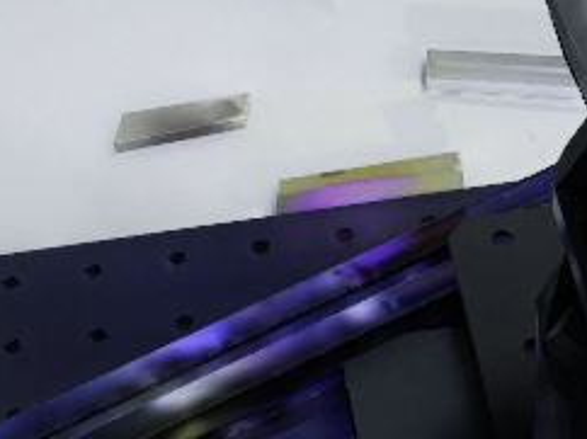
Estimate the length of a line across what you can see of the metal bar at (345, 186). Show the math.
Actual size ≈ 5.8 cm
Edge pixels: (276, 197), (462, 169)
Size in the image = √((462 − 276)² + (197 − 169)²) = 188 px
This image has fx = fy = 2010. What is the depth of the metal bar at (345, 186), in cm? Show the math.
Distance from the camera = focal length × actual size ÷ size in the image = 2010 × 5.8 ÷ 188 = 62.0 cm
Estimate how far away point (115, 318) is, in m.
0.593
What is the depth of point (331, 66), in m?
0.672
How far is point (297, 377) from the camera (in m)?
0.541
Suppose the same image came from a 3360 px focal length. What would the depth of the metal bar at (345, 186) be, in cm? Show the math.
Distance from the camera = focal length × actual size ÷ size in the image = 3360 × 5.8 ÷ 188 = 103.7 cm
